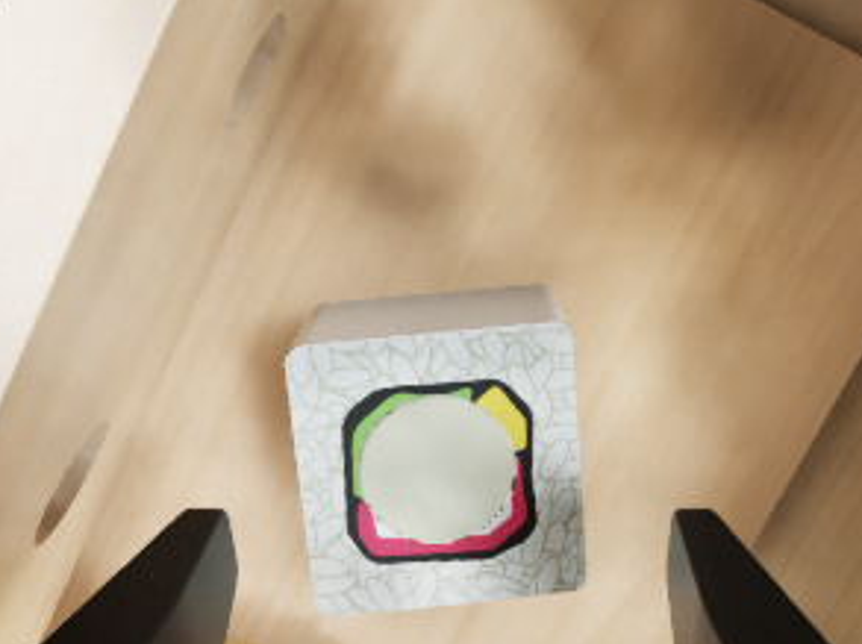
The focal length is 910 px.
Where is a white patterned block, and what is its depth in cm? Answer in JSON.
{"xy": [398, 427], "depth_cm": 11.5}
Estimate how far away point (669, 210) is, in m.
0.13
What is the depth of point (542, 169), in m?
0.13
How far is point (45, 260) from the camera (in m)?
0.06
